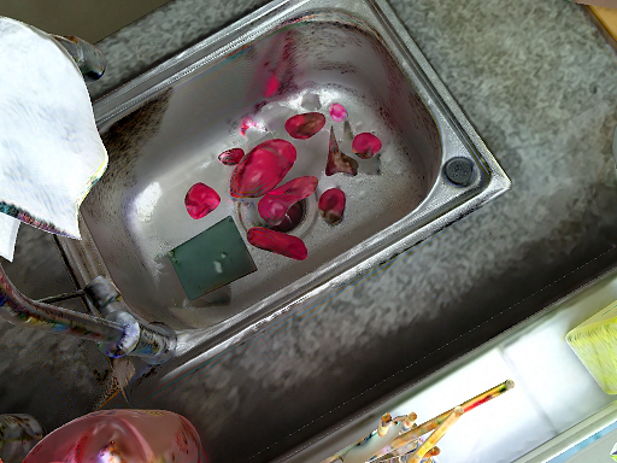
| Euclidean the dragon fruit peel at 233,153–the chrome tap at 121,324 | 385 mm |
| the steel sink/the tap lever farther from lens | the steel sink |
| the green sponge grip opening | 101 mm |
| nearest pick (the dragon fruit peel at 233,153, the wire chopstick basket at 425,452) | the wire chopstick basket |
